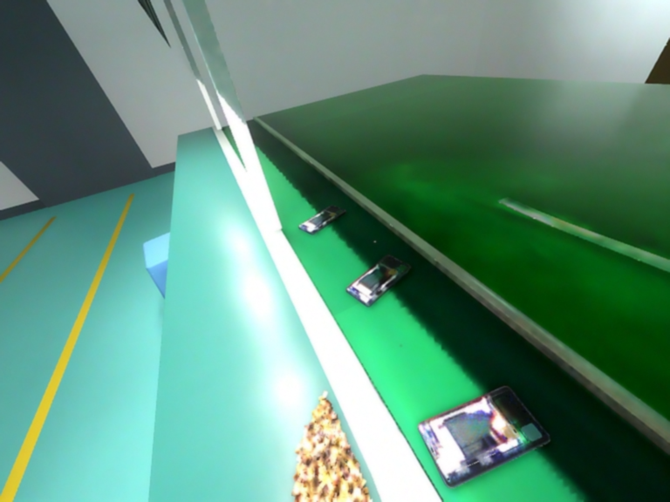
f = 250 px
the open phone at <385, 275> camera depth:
0.635 m
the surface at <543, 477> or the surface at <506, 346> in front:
the surface at <543, 477>
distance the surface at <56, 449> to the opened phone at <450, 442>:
1.705 m
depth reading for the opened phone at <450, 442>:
0.369 m
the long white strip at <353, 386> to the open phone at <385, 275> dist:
0.282 m
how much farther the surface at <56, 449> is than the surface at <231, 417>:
0.697 m
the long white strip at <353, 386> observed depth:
0.430 m
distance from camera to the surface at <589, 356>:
0.424 m
